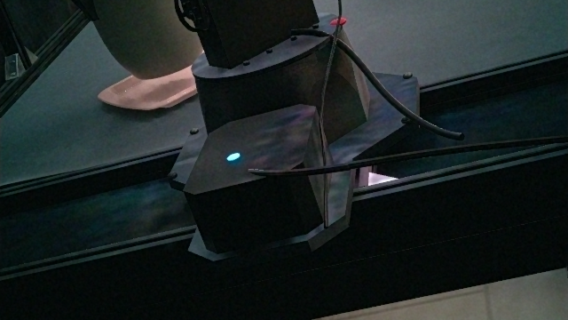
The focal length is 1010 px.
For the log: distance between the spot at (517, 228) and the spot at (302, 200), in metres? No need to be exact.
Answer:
Approximately 0.18m.
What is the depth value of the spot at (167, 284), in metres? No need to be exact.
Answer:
Approximately 0.73m.
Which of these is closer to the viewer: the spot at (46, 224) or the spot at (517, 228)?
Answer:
The spot at (517, 228).
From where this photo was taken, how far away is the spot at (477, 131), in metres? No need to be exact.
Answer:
Approximately 0.78m.
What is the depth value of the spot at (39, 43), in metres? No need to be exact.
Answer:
Approximately 1.47m.
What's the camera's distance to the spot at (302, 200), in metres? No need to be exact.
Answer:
Approximately 0.64m.
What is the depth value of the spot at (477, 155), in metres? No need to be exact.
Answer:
Approximately 0.74m.
